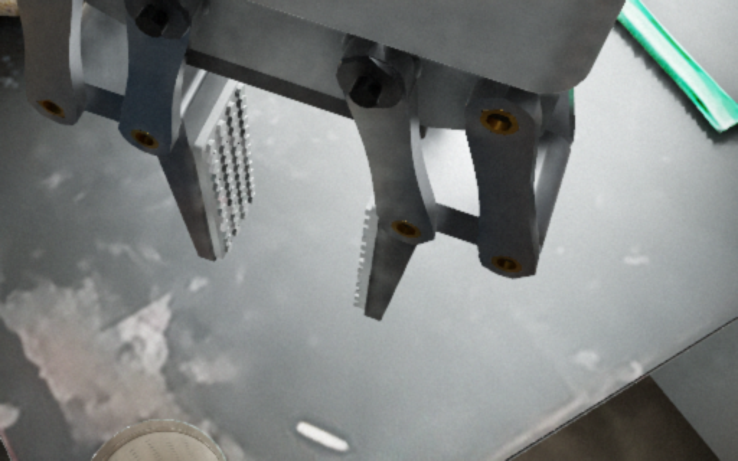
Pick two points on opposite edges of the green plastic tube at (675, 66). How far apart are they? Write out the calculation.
Physical span ≈ 1.2 cm
Opposite edges: (668, 73), (689, 54)
Apparent span = sqrt((689 - 668)^2 + (73 - 54)^2) = 28 px
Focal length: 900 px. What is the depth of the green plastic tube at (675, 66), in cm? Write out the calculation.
Distance from the camera = focal length * physical span / apparent span = 900 * 1.2 / 28 = 38.6 cm
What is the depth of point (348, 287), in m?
0.311
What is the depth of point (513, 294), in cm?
31.4
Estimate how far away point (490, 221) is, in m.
0.158
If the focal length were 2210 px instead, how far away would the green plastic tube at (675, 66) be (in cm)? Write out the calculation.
Distance from the camera = focal length * physical span / apparent span = 2210 * 1.2 / 28 = 94.7 cm
